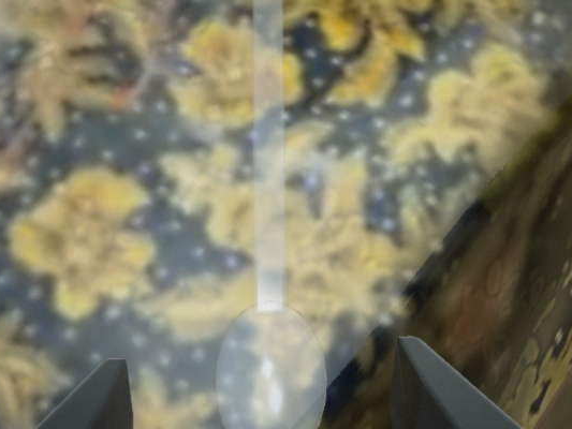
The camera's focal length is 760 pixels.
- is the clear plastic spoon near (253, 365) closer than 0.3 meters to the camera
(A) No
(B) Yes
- B
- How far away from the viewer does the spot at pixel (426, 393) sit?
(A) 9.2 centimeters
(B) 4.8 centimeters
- A
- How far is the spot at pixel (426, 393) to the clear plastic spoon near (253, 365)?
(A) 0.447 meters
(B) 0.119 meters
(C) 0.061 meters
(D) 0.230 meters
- C
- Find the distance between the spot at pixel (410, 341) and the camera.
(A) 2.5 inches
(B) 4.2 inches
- B
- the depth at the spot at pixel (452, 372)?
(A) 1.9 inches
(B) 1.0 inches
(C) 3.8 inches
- C
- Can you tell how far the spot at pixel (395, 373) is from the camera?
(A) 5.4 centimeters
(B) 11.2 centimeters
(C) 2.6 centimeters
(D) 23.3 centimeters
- B
